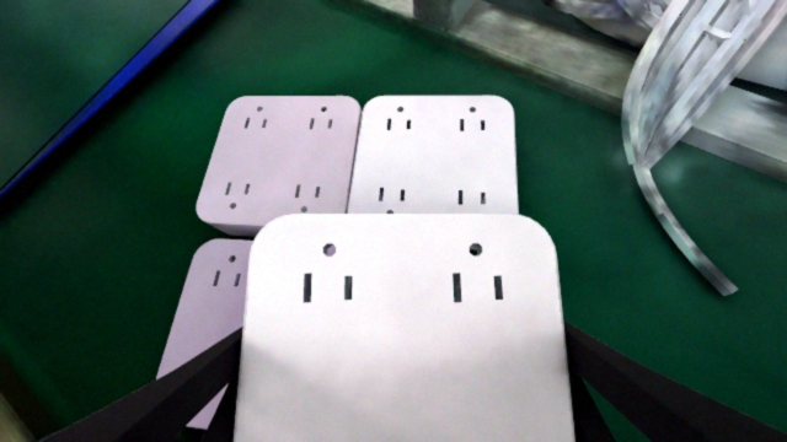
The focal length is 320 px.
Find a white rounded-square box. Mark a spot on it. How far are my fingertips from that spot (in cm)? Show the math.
Where the fingertips would meet: pixel (402, 329), depth ≈ 11.0 cm
White rounded-square box: pixel (240, 198), depth ≈ 18.9 cm
Ahead = object depth - fingertip depth = 18.9 - 11.0 = 7.9 cm
Right of the fingertips ≈ -9.4 cm
Down from the fingertips ≈ -5.1 cm
Distance = sqrt(ahead^2 + right^2 + down^2) = sqrt(7.9^2 + (-9.4)^2 + (-5.1)^2) = 13.3 cm
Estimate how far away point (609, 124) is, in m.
0.207
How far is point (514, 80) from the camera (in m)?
0.227
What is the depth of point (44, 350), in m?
0.195
